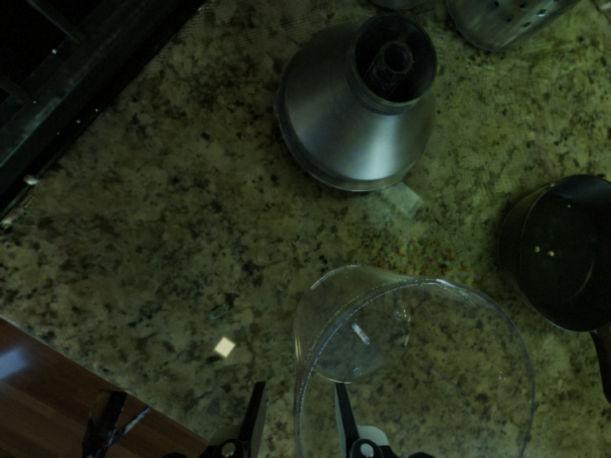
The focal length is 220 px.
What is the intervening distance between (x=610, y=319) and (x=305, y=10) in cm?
43.5

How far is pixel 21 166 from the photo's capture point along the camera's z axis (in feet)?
0.54

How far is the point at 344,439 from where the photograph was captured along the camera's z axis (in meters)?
0.09

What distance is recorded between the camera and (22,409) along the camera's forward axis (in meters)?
0.95

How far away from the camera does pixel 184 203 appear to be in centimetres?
19.3

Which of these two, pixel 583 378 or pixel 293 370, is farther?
pixel 583 378

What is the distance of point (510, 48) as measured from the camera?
0.763 ft

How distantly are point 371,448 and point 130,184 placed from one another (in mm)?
237

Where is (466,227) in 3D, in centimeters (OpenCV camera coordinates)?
(17.4, -0.2, 23.6)

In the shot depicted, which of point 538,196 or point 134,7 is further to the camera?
point 538,196

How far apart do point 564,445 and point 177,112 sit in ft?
1.81

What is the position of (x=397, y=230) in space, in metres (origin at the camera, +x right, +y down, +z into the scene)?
(0.094, 0.001, 0.224)

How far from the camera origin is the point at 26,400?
3.112 ft

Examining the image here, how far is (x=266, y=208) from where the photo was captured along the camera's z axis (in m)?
0.20

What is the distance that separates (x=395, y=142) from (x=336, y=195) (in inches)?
2.85

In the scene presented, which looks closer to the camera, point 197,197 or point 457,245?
point 197,197

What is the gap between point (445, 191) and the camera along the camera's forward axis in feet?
0.76

